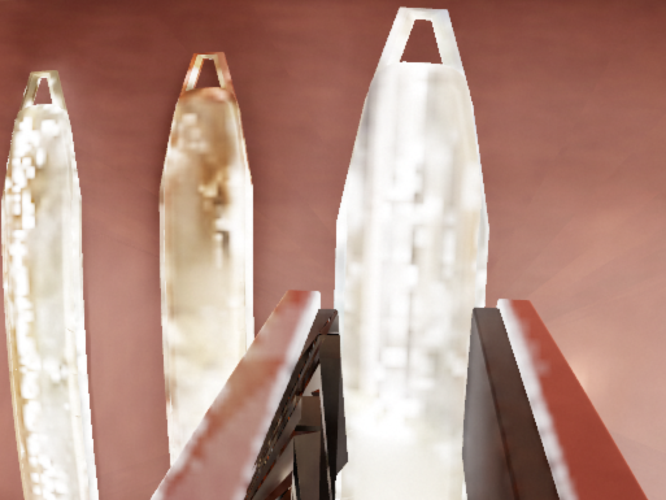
In this picture, how far from the camera is the surface at (x=33, y=122)? 5.3 inches
How much farther into the scene does the surface at (x=416, y=3) lie than the surface at (x=334, y=378)? 2.4 inches
The silver metal strip at pixel (x=381, y=265) is how far from the camera? 3.3 inches
Tell me the distance between the camera and the surface at (x=20, y=398). 5.5 inches
How far does the camera sit from the surface at (x=3, y=244)? 5.5 inches
